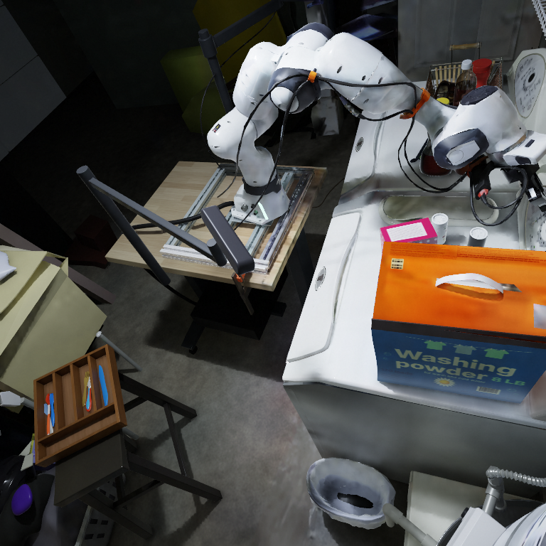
Query: Which is the more distant of the detergent box located at column 500, row 308 and the wire basket located at column 430, row 86?
Result: the wire basket
Query: Range to the point at column 188, row 395?
Result: 203 centimeters
Query: Estimate depth: the white appliance located at column 365, row 170.
Result: 143 centimeters
Query: Say how far the black stool located at column 85, row 477 is from the point at column 208, row 199.
Result: 106 centimeters
Query: please estimate depth for the black stool located at column 85, row 477
Result: 118 centimeters
Query: For this image, determine the depth of the open container located at column 338, row 483.
Result: 158 centimeters
Query: what is distance of the point at column 348, row 406 to the camera
Result: 103 centimeters
